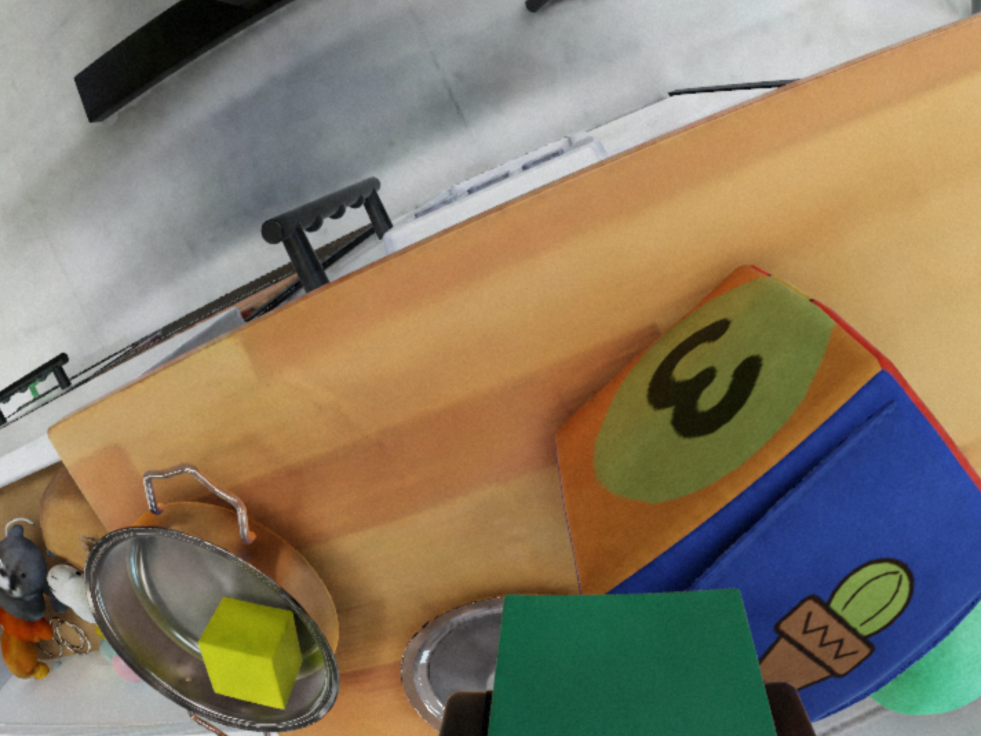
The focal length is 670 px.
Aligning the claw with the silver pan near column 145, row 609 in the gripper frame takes 0.175 metres to the left and 0.096 metres down.
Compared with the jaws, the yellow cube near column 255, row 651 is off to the left.
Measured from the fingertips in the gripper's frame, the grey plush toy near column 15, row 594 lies 0.335 metres to the left, 0.160 metres down and 0.183 metres forward.
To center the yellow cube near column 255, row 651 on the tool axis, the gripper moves 0.114 metres to the left and 0.088 metres down.
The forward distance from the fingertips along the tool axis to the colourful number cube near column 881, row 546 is 0.046 metres.
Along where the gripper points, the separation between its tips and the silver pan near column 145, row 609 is 0.127 metres.
